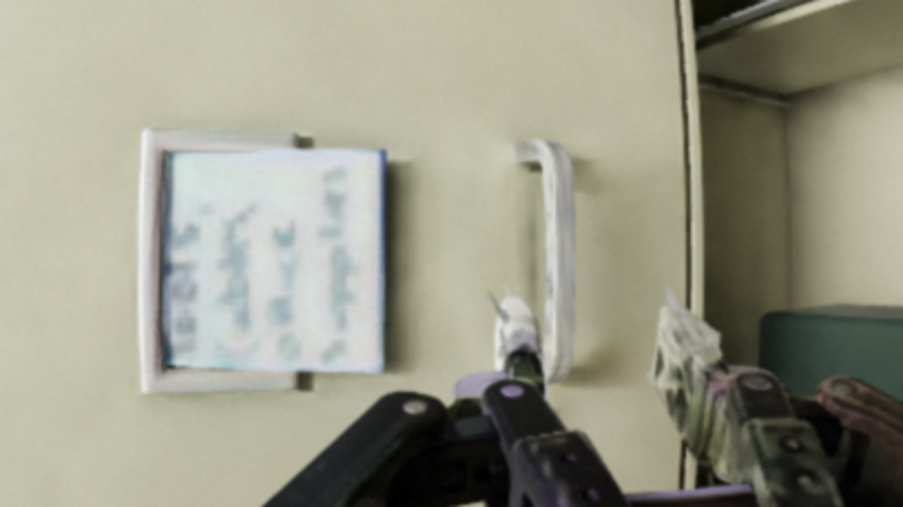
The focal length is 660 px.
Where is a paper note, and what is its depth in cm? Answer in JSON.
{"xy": [279, 218], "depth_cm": 21.6}
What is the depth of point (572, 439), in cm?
9.8
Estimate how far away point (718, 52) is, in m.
0.472
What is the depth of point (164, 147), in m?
0.200
